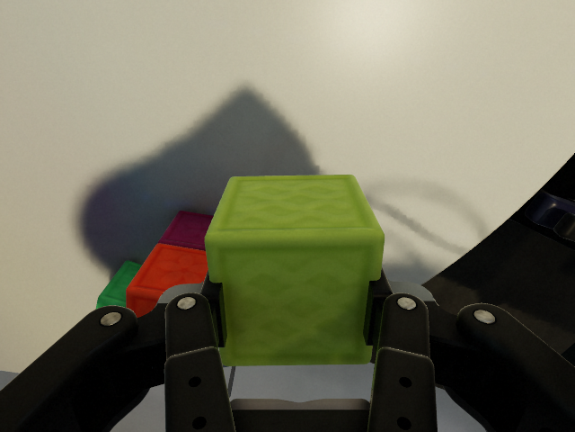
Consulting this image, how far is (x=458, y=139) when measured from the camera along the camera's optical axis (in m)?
0.272

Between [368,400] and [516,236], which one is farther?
[368,400]

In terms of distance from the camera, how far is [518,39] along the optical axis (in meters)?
0.242

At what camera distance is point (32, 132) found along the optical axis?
0.277 metres

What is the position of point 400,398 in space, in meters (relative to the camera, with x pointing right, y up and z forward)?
(0.021, -0.035, 0.068)

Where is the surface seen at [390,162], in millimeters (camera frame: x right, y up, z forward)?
(81, 42, 281)

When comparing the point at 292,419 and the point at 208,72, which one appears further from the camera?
the point at 208,72

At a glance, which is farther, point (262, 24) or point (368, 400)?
point (368, 400)

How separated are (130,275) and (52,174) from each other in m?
0.104

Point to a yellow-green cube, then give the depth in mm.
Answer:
[296, 238], 105 mm

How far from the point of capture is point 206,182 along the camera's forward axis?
0.292m

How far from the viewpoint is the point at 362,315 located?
0.117m

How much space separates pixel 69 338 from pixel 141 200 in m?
0.229

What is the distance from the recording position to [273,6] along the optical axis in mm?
236

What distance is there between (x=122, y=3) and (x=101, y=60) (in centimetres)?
4.1

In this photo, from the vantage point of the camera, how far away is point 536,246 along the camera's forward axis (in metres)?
1.136

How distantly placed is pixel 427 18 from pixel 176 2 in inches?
6.54

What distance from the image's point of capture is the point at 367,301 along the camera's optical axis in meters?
0.114
